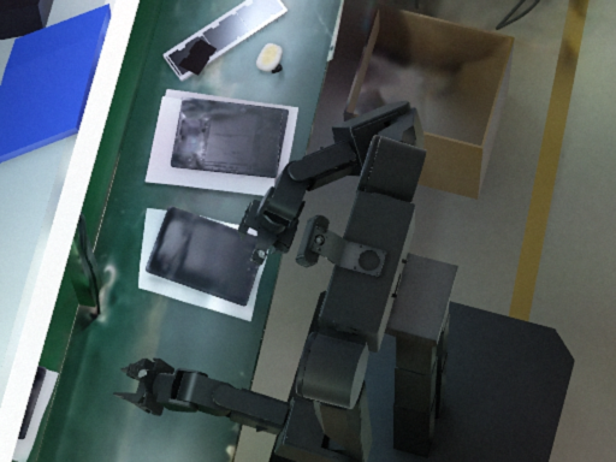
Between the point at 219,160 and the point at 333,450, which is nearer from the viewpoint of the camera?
the point at 333,450

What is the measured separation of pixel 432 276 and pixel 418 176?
0.633 feet

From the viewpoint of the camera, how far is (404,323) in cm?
381.9

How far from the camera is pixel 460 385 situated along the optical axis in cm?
468.6

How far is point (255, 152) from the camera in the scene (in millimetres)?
4367

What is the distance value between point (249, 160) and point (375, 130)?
345 mm

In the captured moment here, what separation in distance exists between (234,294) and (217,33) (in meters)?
0.60

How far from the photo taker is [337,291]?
3.72 meters

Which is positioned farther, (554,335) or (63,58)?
(554,335)

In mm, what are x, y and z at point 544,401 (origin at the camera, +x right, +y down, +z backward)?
(536, 386, -4665)

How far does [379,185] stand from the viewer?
3815 mm

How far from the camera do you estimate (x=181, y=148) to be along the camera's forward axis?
437.7cm

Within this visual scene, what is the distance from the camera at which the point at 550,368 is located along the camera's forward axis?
15.393ft

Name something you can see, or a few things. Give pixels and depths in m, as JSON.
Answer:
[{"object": "long narrow strip", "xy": [219, 33], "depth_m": 4.481}, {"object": "black panel", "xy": [242, 128], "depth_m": 4.389}]

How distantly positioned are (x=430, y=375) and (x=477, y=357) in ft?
2.19

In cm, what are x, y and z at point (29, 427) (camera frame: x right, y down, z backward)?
(-56.5, 39.9, -417.9)

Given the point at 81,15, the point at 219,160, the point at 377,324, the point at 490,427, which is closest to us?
the point at 377,324

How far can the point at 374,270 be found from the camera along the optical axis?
3732 mm
